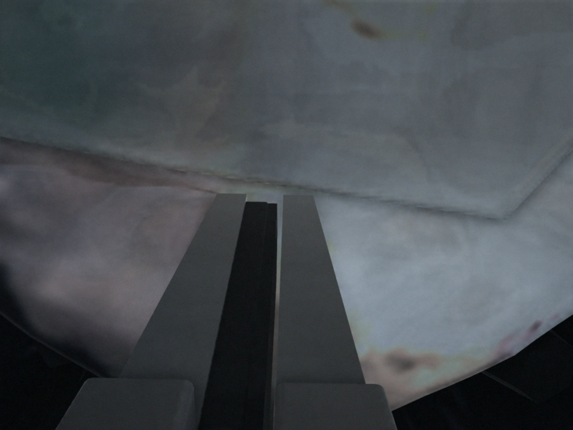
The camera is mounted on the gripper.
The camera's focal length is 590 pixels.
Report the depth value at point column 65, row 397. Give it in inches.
Depth: 5.5 inches.
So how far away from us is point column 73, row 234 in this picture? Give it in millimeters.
The camera is 110 millimeters from point column 73, row 234.
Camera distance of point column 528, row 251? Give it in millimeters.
Looks like 105 millimeters.
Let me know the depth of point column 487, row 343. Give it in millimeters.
It's roughly 109 millimeters from the lens.
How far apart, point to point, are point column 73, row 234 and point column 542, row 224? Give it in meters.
I get 0.085 meters.
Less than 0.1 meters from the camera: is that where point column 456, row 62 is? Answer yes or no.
Yes.
